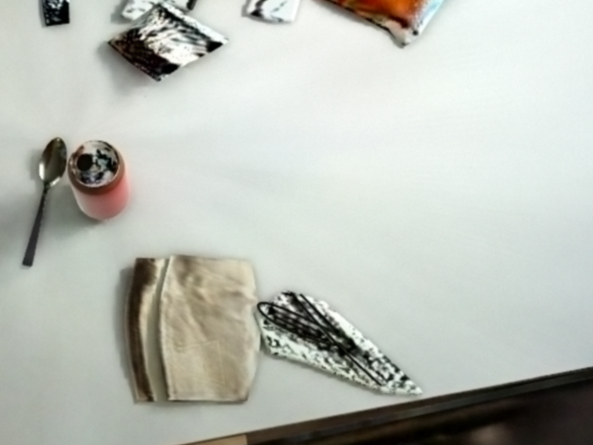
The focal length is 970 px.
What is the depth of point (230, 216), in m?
1.18
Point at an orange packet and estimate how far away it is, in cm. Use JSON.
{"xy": [392, 0], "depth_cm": 125.8}
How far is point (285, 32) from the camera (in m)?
1.27
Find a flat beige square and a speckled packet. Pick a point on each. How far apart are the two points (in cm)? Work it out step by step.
Flat beige square: at (204, 331), depth ≈ 112.3 cm
Speckled packet: at (321, 331), depth ≈ 112.6 cm
Offset in the image plane ≈ 13.7 cm
Depth offset = 112.6 - 112.3 = 0.3 cm
Straight-line distance = √(offset in the image plane² + depth offset²) = √(13.7² + 0.3²) = 13.7 cm
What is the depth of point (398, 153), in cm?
120.6
